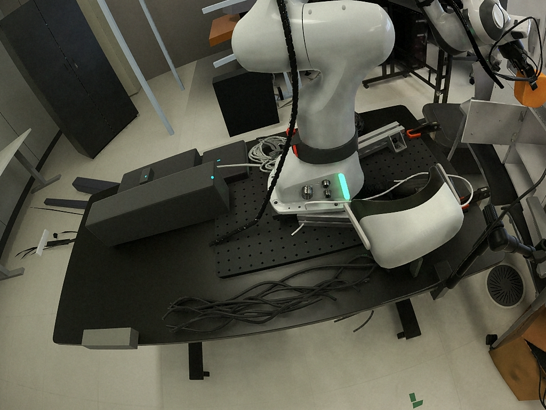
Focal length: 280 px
the spot at (x=225, y=116) distance from lens: 81 inches.
the spot at (x=198, y=327) or the spot at (x=422, y=123) in front: The spot at (x=198, y=327).
the spot at (x=464, y=357) depth from viewpoint: 35 inches.
the spot at (x=435, y=369) z-depth: 36 inches.
camera range to the spot at (x=239, y=104): 79 inches.
